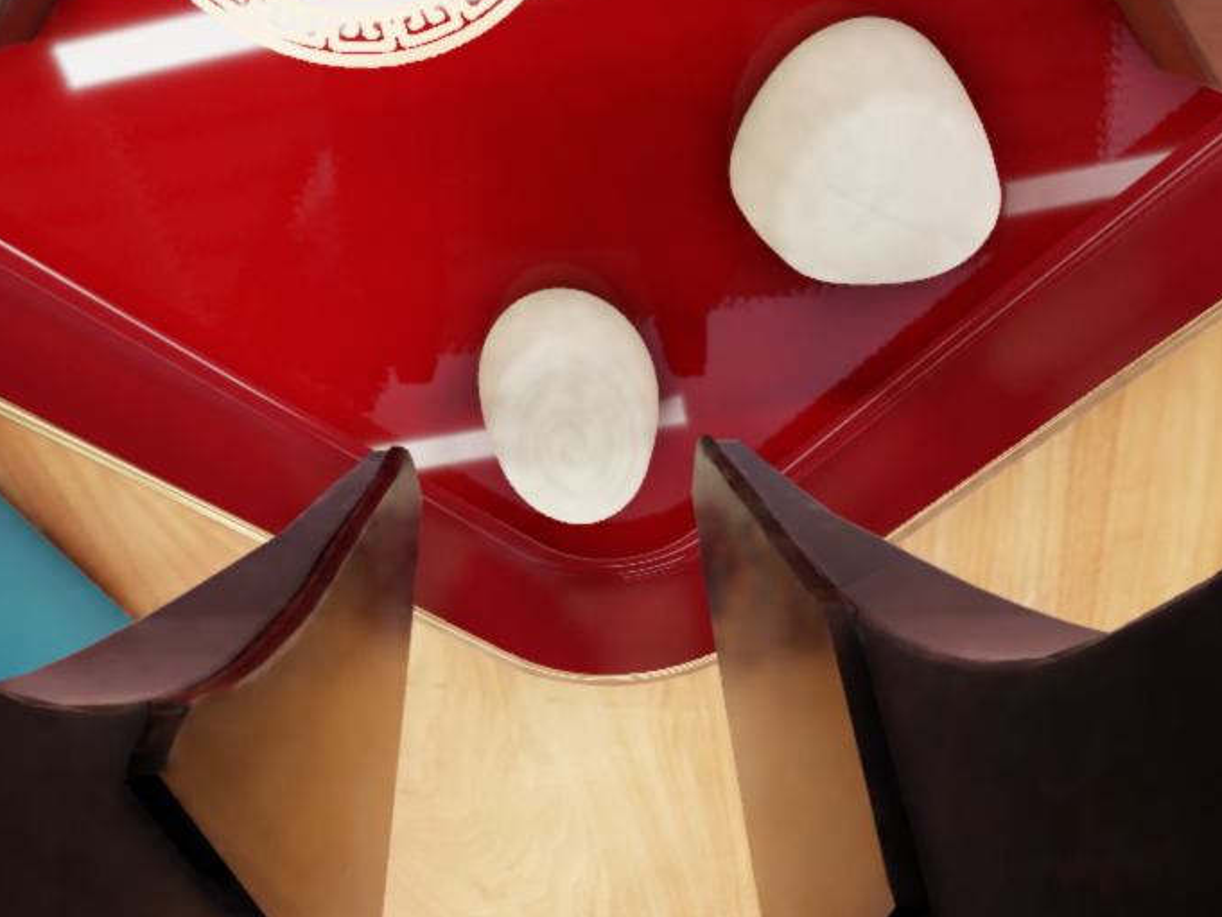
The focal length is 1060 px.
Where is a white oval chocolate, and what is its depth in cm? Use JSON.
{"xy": [602, 393], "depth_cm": 15.0}
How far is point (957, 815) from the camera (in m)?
0.066
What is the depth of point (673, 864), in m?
0.260
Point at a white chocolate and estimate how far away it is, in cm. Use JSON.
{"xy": [826, 180], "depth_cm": 12.3}
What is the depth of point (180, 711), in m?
0.061
